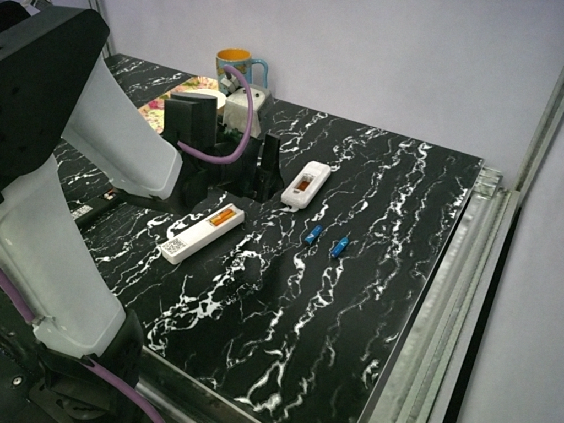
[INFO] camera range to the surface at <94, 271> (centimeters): 36.5
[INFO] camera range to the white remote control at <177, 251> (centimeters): 66.8
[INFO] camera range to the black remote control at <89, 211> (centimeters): 74.8
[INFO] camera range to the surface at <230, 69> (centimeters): 52.4
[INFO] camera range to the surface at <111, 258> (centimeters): 68.5
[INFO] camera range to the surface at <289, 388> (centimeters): 52.4
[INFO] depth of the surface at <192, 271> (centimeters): 66.5
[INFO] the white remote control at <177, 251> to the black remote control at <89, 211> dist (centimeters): 19.8
